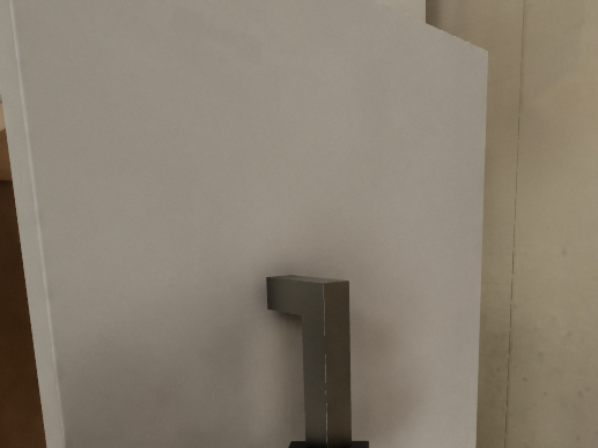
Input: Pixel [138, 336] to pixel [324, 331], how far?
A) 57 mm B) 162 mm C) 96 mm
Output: A)
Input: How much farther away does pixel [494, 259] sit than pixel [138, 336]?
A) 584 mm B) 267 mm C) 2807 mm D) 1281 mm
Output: A)
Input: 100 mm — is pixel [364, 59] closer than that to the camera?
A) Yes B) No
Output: B)
